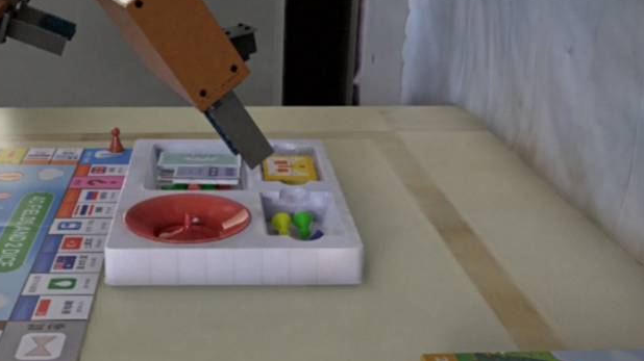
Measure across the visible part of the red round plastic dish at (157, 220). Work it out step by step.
Actual size ≈ 10.1 cm
Edge pixels: (123, 218), (250, 218)
Apparent size = 250 - 123 = 127 px
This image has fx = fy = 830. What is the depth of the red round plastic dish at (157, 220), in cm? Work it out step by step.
Depth = focal length · actual size / apparent size = 830 · 10.1 / 127 = 66.0 cm
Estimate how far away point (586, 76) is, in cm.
76.3
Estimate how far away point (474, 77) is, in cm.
106.1
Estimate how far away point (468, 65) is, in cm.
108.4
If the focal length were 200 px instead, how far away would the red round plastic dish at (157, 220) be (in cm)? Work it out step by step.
Depth = focal length · actual size / apparent size = 200 · 10.1 / 127 = 15.9 cm
